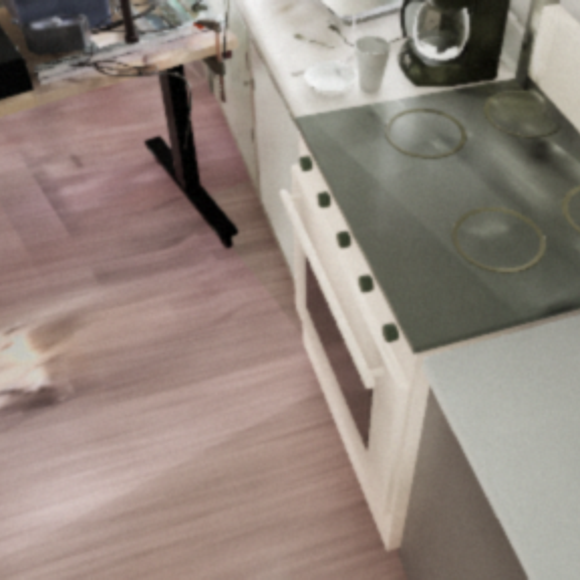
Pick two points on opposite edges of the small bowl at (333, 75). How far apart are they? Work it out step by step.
Physical span ≈ 13.5 cm
Edges: (304, 77), (355, 77)
Apparent span = 355 - 304 = 51 px
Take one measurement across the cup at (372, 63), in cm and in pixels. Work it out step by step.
Physical span ≈ 13.8 cm
Edges: (372, 36), (372, 92)
Apparent span = 92 - 36 = 56 px
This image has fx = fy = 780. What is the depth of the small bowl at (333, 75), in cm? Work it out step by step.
Depth = focal length * physical span / apparent span = 780 * 13.5 / 51 = 206.5 cm
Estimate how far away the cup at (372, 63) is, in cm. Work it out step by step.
Depth = focal length * physical span / apparent span = 780 * 13.8 / 56 = 192.2 cm
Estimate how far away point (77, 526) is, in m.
2.152
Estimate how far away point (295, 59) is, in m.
2.119
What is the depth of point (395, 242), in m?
1.641
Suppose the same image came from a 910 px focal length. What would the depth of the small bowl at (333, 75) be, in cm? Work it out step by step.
Depth = focal length * physical span / apparent span = 910 * 13.5 / 51 = 240.9 cm
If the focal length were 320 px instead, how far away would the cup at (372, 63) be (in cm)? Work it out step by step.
Depth = focal length * physical span / apparent span = 320 * 13.8 / 56 = 78.9 cm
